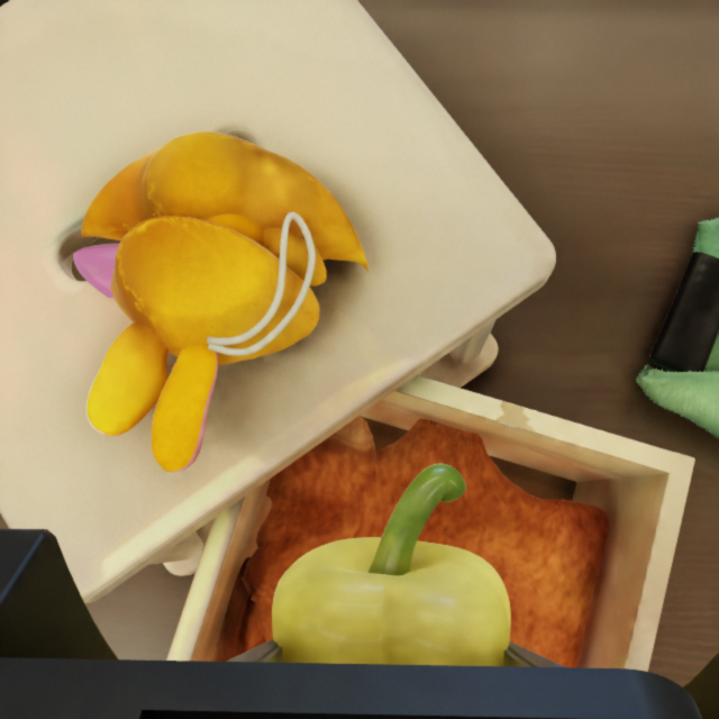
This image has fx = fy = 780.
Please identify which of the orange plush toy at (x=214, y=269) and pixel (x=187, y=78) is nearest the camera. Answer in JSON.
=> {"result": "orange plush toy at (x=214, y=269)"}
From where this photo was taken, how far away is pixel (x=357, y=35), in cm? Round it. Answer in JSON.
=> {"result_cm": 21}
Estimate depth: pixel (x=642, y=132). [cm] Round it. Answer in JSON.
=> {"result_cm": 32}
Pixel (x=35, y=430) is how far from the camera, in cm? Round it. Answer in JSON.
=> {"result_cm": 19}
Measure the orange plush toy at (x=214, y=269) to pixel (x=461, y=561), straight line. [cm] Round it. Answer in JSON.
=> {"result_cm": 8}
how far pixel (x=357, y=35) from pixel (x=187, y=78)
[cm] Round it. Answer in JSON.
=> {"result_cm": 5}
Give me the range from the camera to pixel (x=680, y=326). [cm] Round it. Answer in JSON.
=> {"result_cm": 29}
